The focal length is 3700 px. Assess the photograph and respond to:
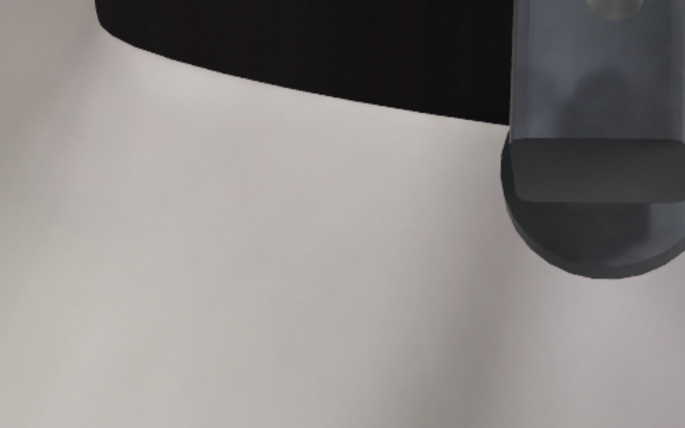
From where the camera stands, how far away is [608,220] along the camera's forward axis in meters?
0.627

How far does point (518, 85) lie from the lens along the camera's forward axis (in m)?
0.598

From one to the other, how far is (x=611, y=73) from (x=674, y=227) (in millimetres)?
40

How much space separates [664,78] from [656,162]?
0.58 inches

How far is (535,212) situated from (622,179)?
0.025 metres

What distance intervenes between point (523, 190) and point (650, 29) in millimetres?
37

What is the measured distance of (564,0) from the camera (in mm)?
602

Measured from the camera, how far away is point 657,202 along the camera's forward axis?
0.618 m

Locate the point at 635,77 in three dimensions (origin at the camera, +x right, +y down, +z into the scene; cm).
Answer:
(4.7, -2.2, 59.6)

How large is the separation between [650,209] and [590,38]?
4.1cm

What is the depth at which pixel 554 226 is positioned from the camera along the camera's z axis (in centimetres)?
62.8

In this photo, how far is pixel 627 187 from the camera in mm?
612

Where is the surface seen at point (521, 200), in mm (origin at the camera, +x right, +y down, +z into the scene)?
(30, -2, 630)

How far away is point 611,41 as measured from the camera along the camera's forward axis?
1.963 feet

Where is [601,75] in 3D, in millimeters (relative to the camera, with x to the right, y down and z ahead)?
(42, -22, 596)

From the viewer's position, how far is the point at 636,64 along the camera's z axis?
59.6 centimetres

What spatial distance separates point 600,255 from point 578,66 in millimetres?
42

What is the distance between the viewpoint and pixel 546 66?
1.961 feet
